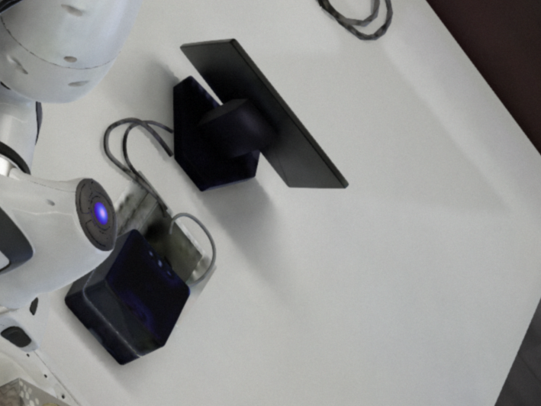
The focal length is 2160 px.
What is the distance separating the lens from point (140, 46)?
2998mm

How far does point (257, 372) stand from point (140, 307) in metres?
0.299

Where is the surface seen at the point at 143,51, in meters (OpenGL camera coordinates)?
(-0.177, 0.210, -2.999)

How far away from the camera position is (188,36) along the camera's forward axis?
10.158ft

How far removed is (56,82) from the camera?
1736mm

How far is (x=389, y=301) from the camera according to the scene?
3215mm

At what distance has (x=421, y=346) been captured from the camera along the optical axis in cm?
323.1

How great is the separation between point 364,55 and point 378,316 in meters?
0.483

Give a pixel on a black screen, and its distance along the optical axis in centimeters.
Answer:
(232, 147), 297.9 centimeters

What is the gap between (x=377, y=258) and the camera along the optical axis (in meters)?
3.237

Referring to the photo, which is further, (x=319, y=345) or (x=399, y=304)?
(x=399, y=304)

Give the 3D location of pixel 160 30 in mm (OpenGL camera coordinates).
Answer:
(-155, 243, -3050)

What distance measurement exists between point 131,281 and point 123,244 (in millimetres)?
51

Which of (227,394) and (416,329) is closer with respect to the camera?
(227,394)

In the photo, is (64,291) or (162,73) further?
(162,73)

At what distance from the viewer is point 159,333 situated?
8.750ft

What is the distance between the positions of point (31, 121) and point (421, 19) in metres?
1.745

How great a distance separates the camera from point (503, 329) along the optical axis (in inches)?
135.01
